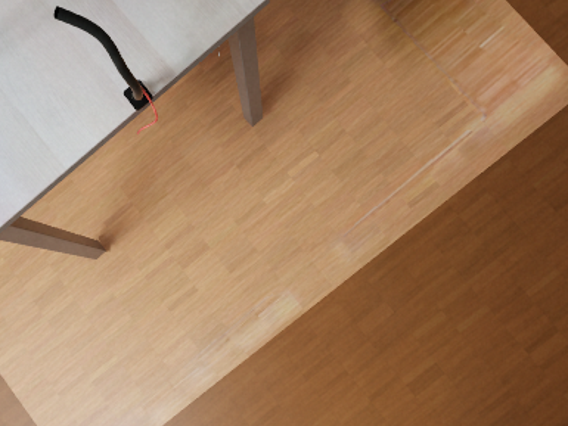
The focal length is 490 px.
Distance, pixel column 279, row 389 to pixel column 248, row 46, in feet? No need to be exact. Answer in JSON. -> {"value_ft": 3}
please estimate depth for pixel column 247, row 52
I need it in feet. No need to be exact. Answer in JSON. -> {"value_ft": 4}
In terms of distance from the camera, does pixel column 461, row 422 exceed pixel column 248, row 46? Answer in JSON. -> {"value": true}
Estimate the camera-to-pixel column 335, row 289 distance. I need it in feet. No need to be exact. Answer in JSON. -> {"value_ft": 5}
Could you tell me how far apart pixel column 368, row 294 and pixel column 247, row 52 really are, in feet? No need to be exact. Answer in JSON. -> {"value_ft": 3}
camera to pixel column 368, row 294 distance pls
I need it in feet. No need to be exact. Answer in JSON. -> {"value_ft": 5}
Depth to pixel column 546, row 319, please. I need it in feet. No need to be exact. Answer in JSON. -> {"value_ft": 5}
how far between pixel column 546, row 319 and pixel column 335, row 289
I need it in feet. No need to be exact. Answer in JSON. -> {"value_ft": 2}
